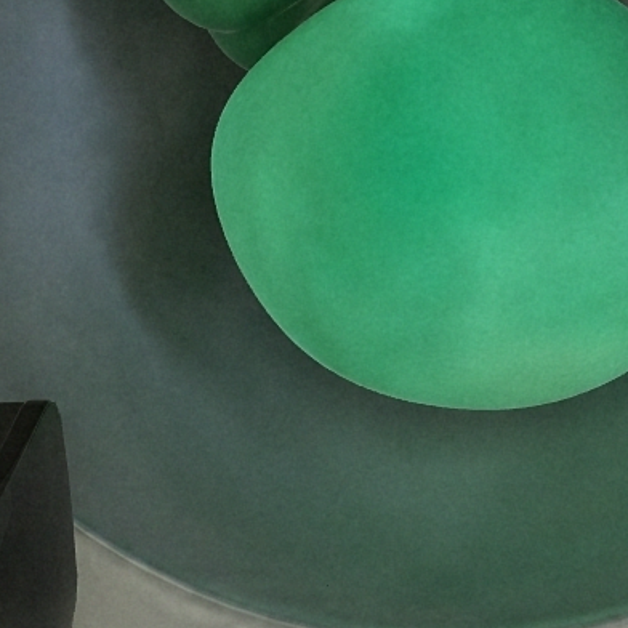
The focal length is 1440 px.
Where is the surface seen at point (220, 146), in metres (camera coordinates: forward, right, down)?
(0.181, -0.012, -0.021)

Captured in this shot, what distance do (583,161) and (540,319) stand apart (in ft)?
0.06

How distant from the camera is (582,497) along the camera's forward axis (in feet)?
0.65

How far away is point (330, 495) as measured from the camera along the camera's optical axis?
7.85 inches

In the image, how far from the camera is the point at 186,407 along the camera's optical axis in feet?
0.66

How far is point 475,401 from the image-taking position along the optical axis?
0.18 metres

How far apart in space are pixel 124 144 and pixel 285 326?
0.159ft

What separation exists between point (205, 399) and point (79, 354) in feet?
0.07

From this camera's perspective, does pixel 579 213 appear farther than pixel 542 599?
No

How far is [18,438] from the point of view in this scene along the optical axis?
112mm

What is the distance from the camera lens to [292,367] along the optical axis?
213 mm

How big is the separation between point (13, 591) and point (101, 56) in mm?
116

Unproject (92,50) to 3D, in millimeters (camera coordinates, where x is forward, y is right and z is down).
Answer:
(207, -32, -38)

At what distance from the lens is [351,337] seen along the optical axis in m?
0.17

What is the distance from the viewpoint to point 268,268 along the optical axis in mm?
172

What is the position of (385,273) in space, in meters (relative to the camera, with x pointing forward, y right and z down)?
(0.164, 0.008, -0.005)

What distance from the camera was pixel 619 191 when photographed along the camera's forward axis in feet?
0.53

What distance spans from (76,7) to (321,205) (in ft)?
0.20
